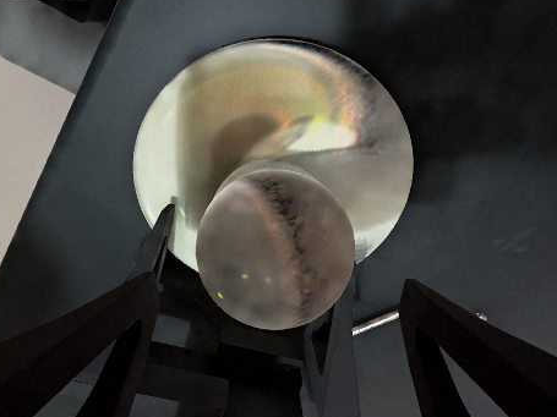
(1) Determine whether the light bulb at (266, 273) or point (213, 135) is closer to the camera.
Solution: The closer one is the light bulb at (266, 273).
(2) point (59, 294) vs point (362, 78), which is further away
Solution: That would be point (59, 294).
(3) Which is farther away in this picture, point (153, 298) or point (229, 69)?
Solution: Point (229, 69).
(4) What's the range from the camera to point (339, 34)? [inches]
Solution: 6.5 inches or so.
